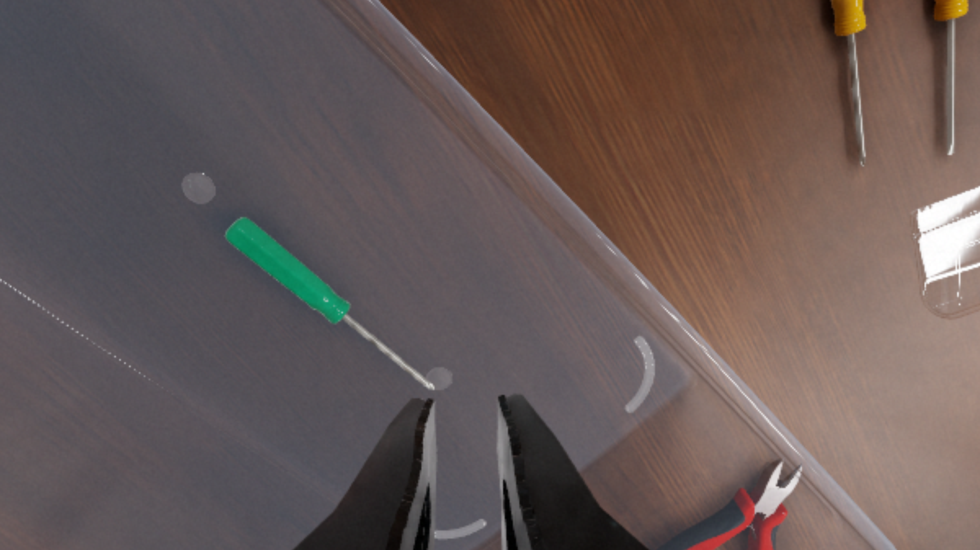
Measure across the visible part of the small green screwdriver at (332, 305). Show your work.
Physical size ≈ 10.1 cm
Edges: (232, 225), (432, 385)
Size in pixels = √((432 - 232)² + (385 - 225)²) = 256 px
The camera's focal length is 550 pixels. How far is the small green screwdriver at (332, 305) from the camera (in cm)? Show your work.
Distance = focal length · physical size / size in pixels = 550 · 10.1 / 256 = 21.7 cm
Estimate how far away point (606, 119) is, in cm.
19.7
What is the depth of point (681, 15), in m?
0.185
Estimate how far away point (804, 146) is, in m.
0.205
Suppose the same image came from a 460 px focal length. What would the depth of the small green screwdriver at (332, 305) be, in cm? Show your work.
Distance = focal length · physical size / size in pixels = 460 · 10.1 / 256 = 18.1 cm
